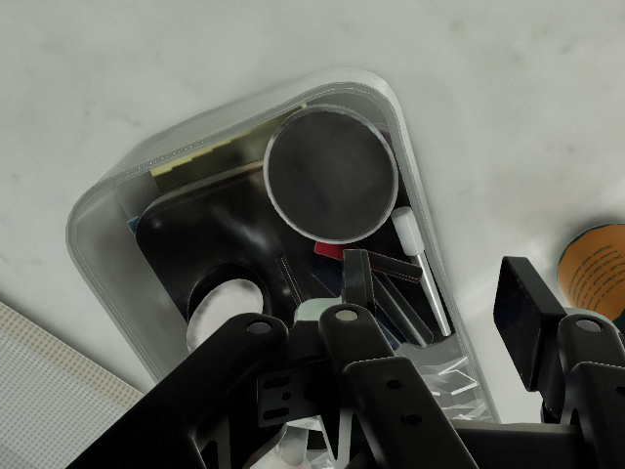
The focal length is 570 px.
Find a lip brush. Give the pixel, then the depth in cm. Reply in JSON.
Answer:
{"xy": [404, 217], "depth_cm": 24.7}

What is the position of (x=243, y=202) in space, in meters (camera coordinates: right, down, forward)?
(-0.031, -0.014, 0.261)

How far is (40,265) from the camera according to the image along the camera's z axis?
0.30 m

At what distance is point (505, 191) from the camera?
0.27m

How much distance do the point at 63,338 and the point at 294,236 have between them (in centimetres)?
14.8

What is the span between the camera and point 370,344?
0.11 meters

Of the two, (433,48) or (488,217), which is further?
(488,217)

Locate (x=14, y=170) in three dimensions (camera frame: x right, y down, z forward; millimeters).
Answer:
(-141, -30, 275)

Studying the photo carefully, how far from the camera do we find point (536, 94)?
0.803 ft

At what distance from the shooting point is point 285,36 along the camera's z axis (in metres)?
0.24

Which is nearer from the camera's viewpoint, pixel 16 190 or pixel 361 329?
pixel 361 329

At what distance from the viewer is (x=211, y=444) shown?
10.2 centimetres

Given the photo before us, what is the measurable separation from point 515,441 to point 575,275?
181 mm

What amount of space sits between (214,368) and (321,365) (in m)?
0.03

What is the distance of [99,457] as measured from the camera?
0.276 ft

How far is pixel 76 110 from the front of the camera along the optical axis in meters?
0.26

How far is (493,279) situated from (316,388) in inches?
7.36

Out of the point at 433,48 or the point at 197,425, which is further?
the point at 433,48

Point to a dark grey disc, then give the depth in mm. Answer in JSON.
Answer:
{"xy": [344, 167], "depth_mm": 233}

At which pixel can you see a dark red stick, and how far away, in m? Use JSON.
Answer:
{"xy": [389, 267], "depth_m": 0.250}
